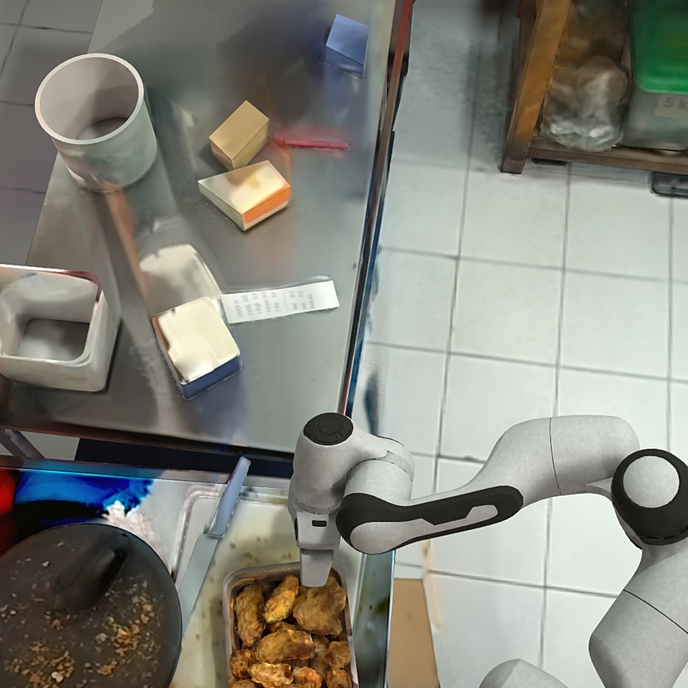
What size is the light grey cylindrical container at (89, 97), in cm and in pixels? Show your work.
Physical size ≈ 25.8 cm
Opposite edges: (66, 61), (139, 179)
Apparent size = √((139 - 66)² + (179 - 61)²) = 139 px
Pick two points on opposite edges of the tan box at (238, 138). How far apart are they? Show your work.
Physical size ≈ 12.9 cm
Opposite edges: (218, 160), (263, 114)
Apparent size = √((263 - 218)² + (160 - 114)²) = 64 px
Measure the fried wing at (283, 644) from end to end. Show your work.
Physical size ≈ 8.8 cm
Opposite edges: (255, 651), (311, 639)
Apparent size = √((311 - 255)² + (651 - 639)²) = 57 px
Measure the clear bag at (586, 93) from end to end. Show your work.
Physical size ≈ 25.4 cm
Opposite edges: (579, 147), (592, 56)
Apparent size = √((592 - 579)² + (147 - 56)²) = 92 px
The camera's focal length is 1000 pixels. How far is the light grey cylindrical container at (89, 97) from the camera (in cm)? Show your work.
Depth = focal length × physical size / apparent size = 1000 × 25.8 / 139 = 185.6 cm
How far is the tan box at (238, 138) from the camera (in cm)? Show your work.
Depth = focal length × physical size / apparent size = 1000 × 12.9 / 64 = 201.6 cm
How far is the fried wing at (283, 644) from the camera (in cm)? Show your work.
Depth = focal length × physical size / apparent size = 1000 × 8.8 / 57 = 154.4 cm
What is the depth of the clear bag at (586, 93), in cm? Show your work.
Depth = focal length × physical size / apparent size = 1000 × 25.4 / 92 = 276.1 cm
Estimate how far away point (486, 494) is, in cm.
134.5
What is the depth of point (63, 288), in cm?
176.4
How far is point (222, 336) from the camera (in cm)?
177.9
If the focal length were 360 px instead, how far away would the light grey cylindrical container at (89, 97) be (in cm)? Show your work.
Depth = focal length × physical size / apparent size = 360 × 25.8 / 139 = 66.8 cm
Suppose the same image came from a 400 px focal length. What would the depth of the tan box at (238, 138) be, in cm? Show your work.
Depth = focal length × physical size / apparent size = 400 × 12.9 / 64 = 80.6 cm
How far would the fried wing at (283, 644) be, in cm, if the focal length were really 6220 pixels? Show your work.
Depth = focal length × physical size / apparent size = 6220 × 8.8 / 57 = 960.3 cm
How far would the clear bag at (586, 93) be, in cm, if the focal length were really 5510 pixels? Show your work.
Depth = focal length × physical size / apparent size = 5510 × 25.4 / 92 = 1521.2 cm
